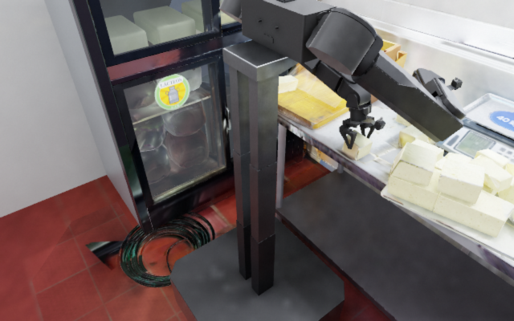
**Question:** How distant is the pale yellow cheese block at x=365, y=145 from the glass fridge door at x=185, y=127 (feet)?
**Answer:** 3.1

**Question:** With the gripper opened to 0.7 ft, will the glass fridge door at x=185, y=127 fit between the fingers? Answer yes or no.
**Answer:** no

